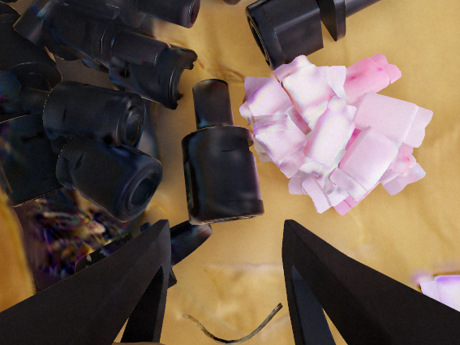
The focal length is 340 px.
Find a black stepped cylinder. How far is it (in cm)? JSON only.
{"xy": [230, 161], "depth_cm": 11.6}
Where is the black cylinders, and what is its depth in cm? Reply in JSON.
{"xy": [66, 153], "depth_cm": 12.7}
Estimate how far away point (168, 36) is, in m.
0.157
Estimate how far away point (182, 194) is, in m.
0.140
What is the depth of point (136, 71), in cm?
14.2
